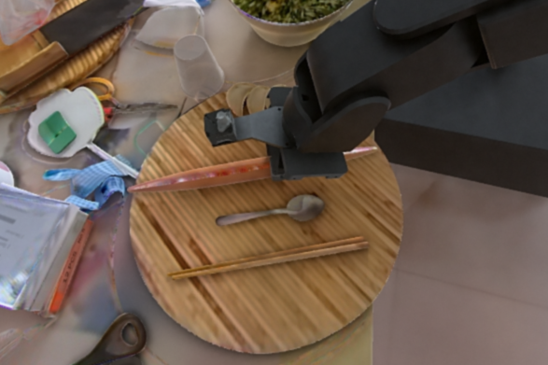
Q1. The clear plastic cup — how long is it?
A1. Approximately 9.4 centimeters.

Q2. Report the depth value at the wooden rolling pin at (208, 175).
A2. Depth: 39.2 centimeters.

Q3. How much is the distance from the dark cleaver at (63, 34) to the clear plastic cup at (193, 77)?
A3. I get 28.2 centimeters.

Q4. What distance is the clear plastic cup from the camera at?
A4. I'd say 46.5 centimeters.

